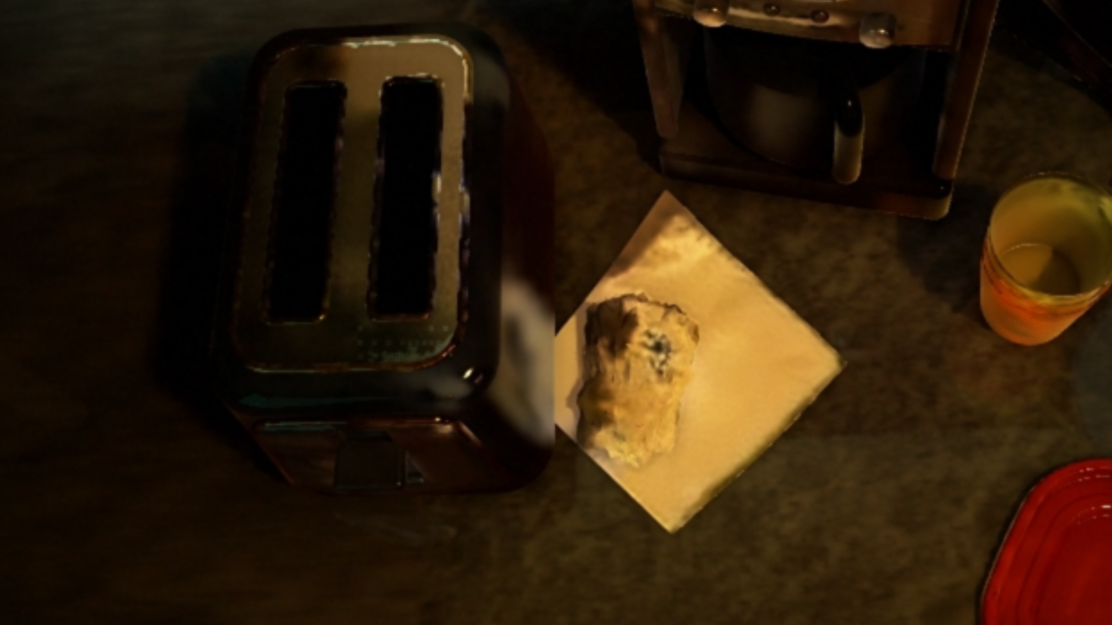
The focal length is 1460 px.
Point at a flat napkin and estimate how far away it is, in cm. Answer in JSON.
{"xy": [746, 326], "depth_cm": 94.0}
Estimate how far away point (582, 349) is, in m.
0.938
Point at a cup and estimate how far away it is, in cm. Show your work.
Pixel: (1029, 227)
Endpoints: (1057, 171), (1057, 306)
Size in pixels = 306 − 171 = 135 px
True size ≈ 7.9 cm
Distance from the camera = focal length × true size ÷ size in pixels = 1460 × 7.9 ÷ 135 = 85.4 cm
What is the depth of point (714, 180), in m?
0.969
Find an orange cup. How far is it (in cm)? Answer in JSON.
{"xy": [1007, 326], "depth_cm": 88.9}
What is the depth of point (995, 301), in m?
0.864
